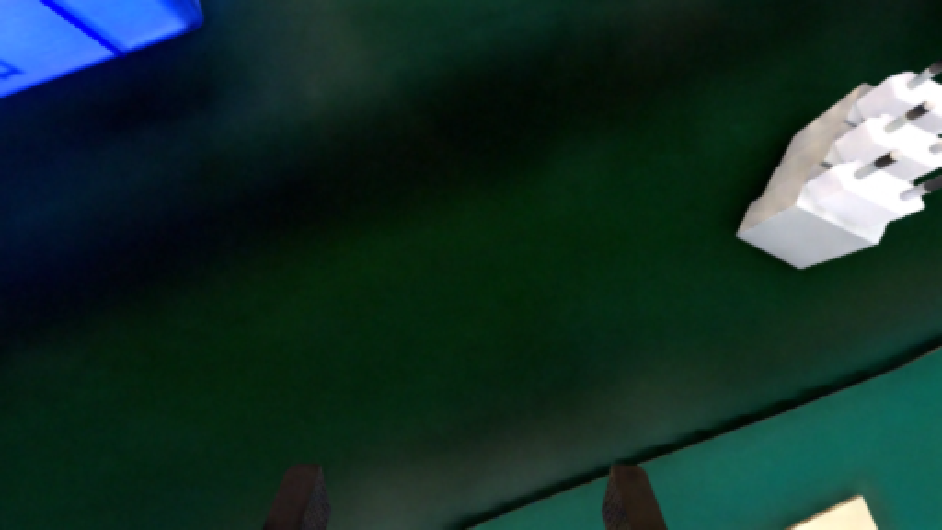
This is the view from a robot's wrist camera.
> What's the sideways correction so the jaws line up with point (94, 83)? Give it in m. Reply in plain English.
Around 0.229 meters to the left.
> how far left right up down to get on the white plug seen at (828, 230)
Give it in m. Reply in plain English.
Shift it 0.159 meters to the right and 0.019 meters up.
> What two moves in the plane at right angles to the fingers would put the TCP in line with point (551, 223)? Give it in m. Reply in plain English.
Shift 0.045 meters to the right and 0.002 meters up.
> Determine if the end effector, advanced 0.15 meters along its pointing direction, would still be short of the white plug seen at (828, 230).
no
> Is point (254, 295) on the gripper's line, within 0.05 meters?
no
